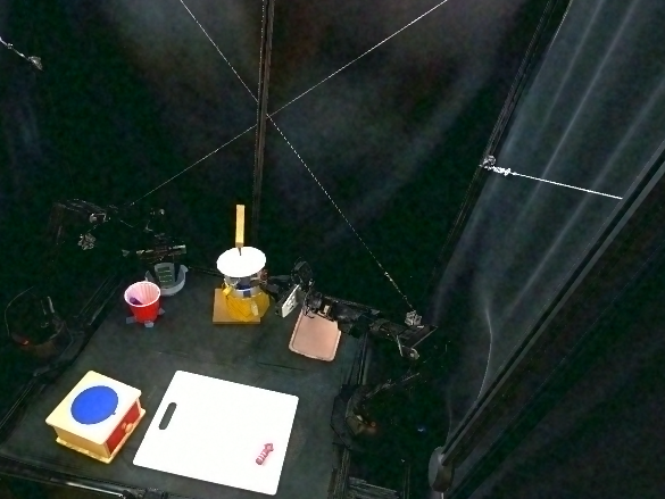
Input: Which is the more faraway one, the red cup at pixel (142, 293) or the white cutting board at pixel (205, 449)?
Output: the red cup
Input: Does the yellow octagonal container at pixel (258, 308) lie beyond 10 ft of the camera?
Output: nope
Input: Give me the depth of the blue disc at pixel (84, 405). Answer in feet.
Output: ~3.6 ft
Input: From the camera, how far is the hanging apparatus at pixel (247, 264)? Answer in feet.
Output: ~4.1 ft
